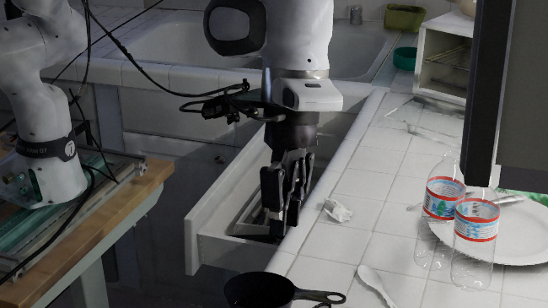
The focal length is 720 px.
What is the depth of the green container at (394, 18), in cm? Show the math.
Real size ≈ 12.5 cm
Opposite edges: (384, 15), (424, 20)
Apparent size = √((424 − 384)² + (20 − 15)²) = 40 px
Distance = focal length × real size ÷ apparent size = 720 × 12.5 ÷ 40 = 225.0 cm
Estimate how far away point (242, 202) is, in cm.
170.5
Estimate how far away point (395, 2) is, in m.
2.389
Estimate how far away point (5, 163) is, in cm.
154.6
